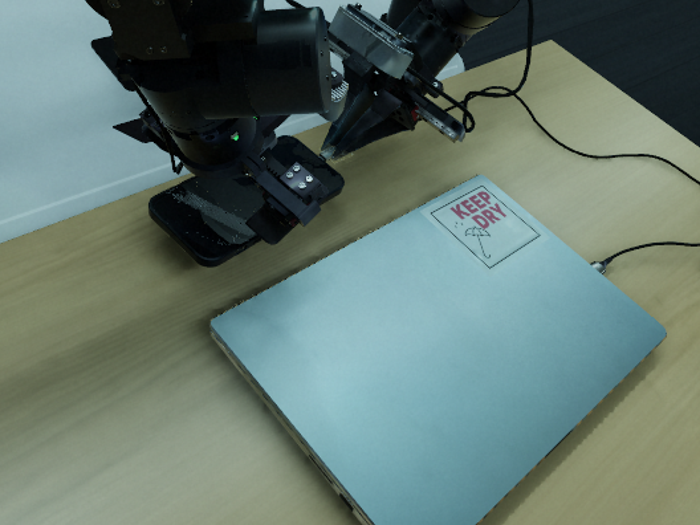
The distance separating the point at (393, 11) and the laptop at (394, 345) is roughly 45 cm.
The point at (52, 130) and the point at (466, 427) sit about 45 cm from each other.
The nearer to the camera, of the laptop at (394, 345) and the point at (106, 105), is the laptop at (394, 345).
The point at (466, 427) has a depth from the camera of 49 cm.
The point at (52, 130) lies at roughly 62 cm from the camera.
From the viewpoint of this photo, the point at (223, 1) is 38 cm away.
